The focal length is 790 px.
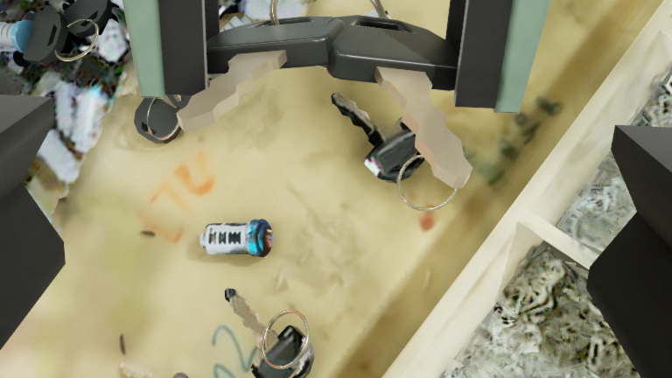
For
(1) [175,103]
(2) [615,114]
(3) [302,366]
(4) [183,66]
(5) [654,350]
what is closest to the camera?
(5) [654,350]

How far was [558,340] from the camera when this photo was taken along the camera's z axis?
0.277 m

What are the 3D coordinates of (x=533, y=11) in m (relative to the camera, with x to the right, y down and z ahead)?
(0.034, -0.031, 0.137)

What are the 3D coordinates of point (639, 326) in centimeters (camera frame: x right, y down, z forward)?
(3.2, 1.4, 8.2)

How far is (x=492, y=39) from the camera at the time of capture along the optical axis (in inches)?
5.52

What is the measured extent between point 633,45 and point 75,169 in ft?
0.866

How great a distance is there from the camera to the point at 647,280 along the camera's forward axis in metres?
0.086

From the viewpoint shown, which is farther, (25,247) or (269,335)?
(269,335)

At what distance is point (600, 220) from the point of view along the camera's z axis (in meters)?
0.283

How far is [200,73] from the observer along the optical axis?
0.471ft

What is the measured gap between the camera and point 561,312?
0.917ft

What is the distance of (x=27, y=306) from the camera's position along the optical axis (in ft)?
0.282

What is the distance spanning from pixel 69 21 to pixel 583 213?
26.1cm

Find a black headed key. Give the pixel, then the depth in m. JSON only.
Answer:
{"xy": [400, 166], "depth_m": 0.326}

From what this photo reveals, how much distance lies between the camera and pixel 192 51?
0.464 feet

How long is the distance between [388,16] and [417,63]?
0.199m

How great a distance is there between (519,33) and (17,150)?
0.090 m

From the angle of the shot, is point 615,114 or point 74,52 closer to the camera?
point 615,114
